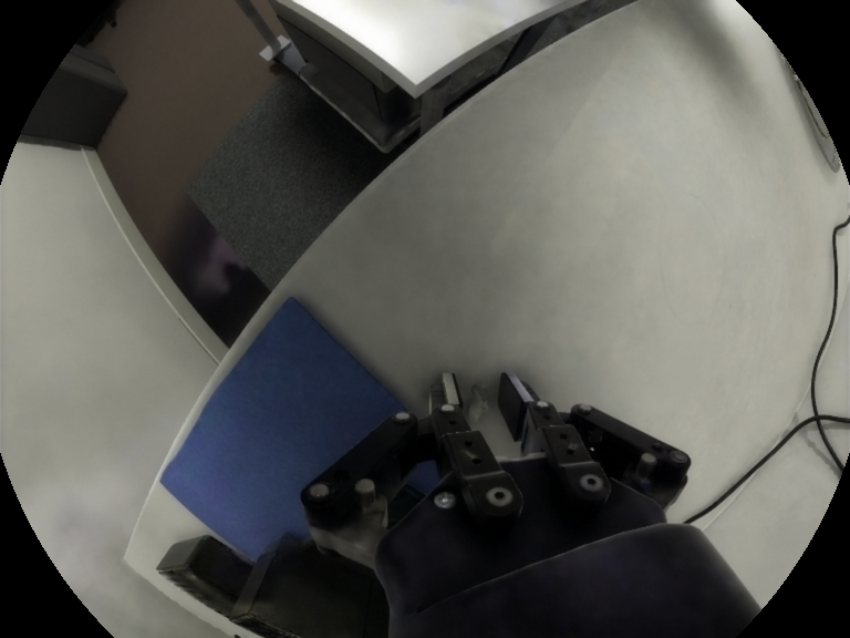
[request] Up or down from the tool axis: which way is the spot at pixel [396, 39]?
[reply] up
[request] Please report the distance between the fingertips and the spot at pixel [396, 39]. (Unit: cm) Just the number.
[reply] 35.1
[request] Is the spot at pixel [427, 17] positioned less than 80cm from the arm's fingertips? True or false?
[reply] True.
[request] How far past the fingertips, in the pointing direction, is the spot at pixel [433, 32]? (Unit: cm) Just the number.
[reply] 14.4
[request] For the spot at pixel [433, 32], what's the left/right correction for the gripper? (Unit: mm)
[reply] 17 left
